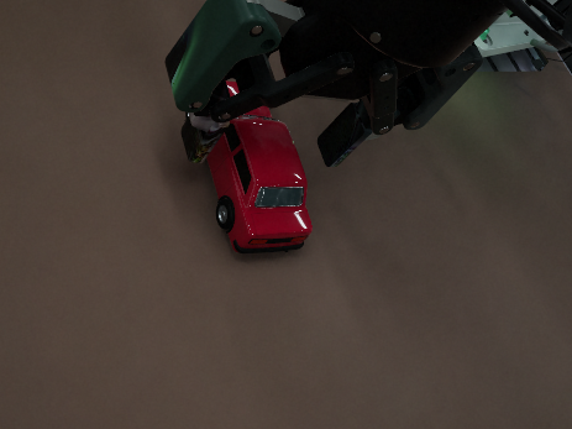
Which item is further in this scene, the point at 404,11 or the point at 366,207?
the point at 366,207

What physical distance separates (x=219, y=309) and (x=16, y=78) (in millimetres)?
160

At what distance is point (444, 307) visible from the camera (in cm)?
40.0

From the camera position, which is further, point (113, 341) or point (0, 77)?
point (0, 77)

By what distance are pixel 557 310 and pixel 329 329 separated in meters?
0.211

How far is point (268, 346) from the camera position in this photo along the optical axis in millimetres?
316

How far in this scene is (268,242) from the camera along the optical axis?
32.9 cm

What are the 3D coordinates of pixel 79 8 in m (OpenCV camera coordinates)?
(-0.123, -0.123, 0.363)

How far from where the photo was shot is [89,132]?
323 millimetres

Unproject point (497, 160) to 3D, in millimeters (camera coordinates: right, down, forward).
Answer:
(174, -45, 521)

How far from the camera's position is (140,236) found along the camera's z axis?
30.8 cm

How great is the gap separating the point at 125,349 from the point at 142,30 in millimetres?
206

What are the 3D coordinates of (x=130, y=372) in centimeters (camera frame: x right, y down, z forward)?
(-7.0, 7.1, 27.1)

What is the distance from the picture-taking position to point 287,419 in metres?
0.301

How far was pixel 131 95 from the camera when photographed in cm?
35.1

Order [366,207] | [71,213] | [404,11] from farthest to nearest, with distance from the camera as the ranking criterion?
[366,207] > [71,213] > [404,11]

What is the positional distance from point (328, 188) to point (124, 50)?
152 millimetres

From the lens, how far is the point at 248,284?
329 mm

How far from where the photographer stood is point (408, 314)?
0.380 m

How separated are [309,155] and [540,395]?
0.216 meters

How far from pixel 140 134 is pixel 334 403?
0.180m

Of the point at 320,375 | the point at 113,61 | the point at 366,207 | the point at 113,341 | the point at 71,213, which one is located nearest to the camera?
the point at 113,341
